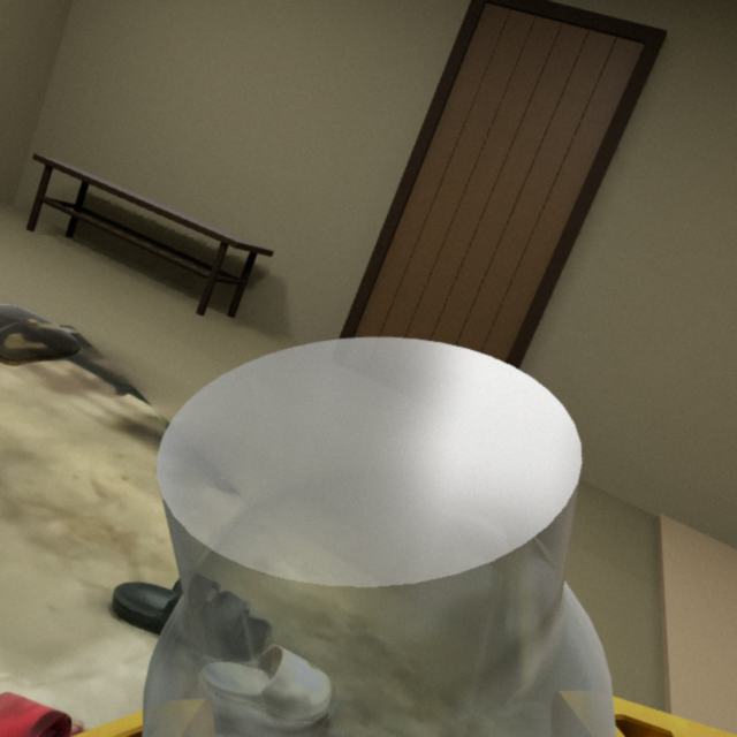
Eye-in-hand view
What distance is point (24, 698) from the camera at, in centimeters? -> ~85.4 centimeters
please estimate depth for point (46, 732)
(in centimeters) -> ~86.6 centimeters
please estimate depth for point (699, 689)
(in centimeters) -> ~168.2 centimeters
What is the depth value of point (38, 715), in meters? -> ~0.828 meters
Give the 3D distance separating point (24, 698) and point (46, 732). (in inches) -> ~2.1 inches
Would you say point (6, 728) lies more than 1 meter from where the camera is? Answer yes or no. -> no
